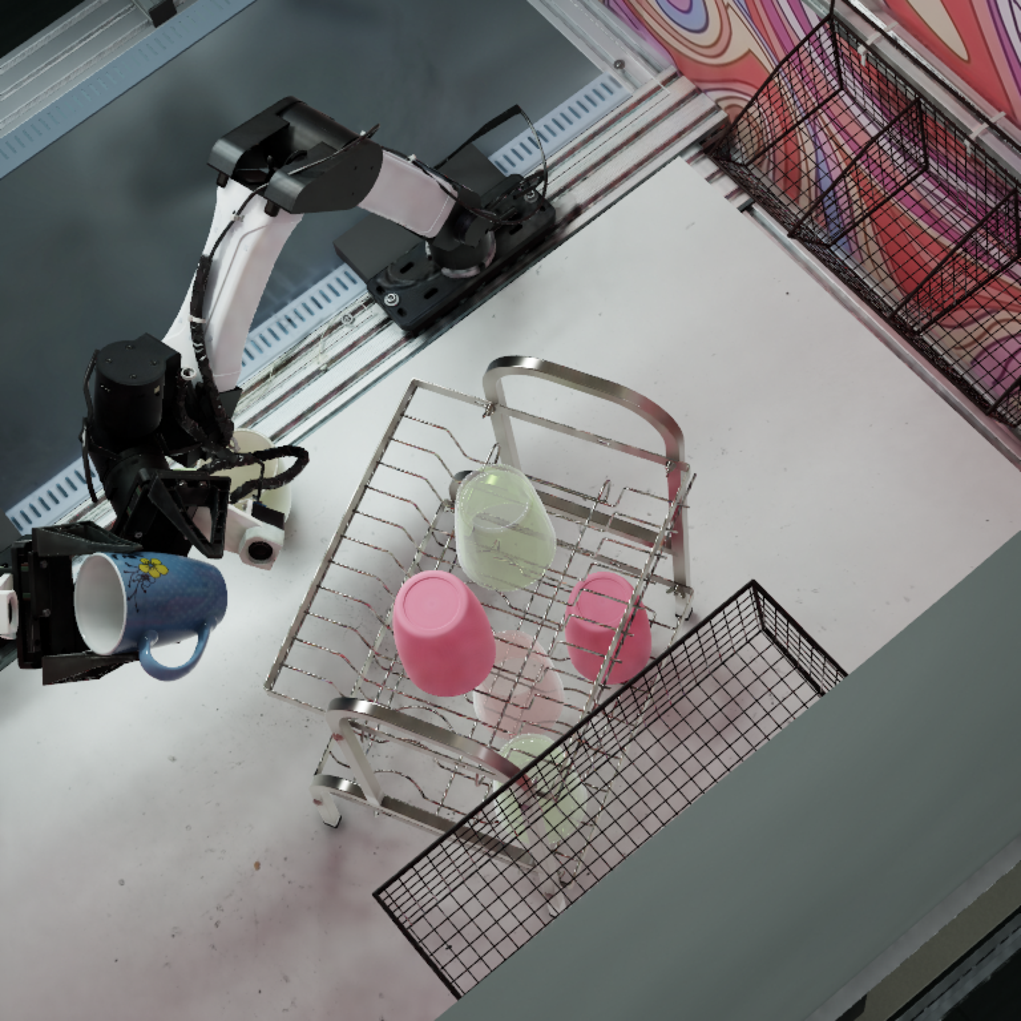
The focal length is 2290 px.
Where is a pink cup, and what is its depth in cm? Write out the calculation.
Position in the image: (448, 620)
Edges: (396, 648), (487, 618)
Size in the image = sqrt((487 - 396)**2 + (648 - 618)**2) = 96 px
Actual size ~ 7.5 cm
Distance from the camera = focal length * actual size / size in the image = 2290 * 7.5 / 96 = 178.9 cm
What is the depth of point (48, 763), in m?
2.14
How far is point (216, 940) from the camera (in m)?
2.05
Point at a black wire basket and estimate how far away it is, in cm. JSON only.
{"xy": [830, 17], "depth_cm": 194.8}
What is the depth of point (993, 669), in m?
1.36
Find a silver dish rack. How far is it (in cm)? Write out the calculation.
Position in the image: (565, 509)
Edges: (333, 536), (611, 671)
Size in the image = sqrt((611 - 333)**2 + (671 - 536)**2) = 309 px
Actual size ~ 25.9 cm
Distance from the camera = focal length * actual size / size in the image = 2290 * 25.9 / 309 = 191.9 cm
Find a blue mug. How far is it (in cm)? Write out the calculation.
Position in the image: (145, 589)
Edges: (77, 576), (209, 632)
Size in the image = sqrt((209 - 77)**2 + (632 - 576)**2) = 143 px
Actual size ~ 11.5 cm
Distance from the camera = focal length * actual size / size in the image = 2290 * 11.5 / 143 = 184.2 cm
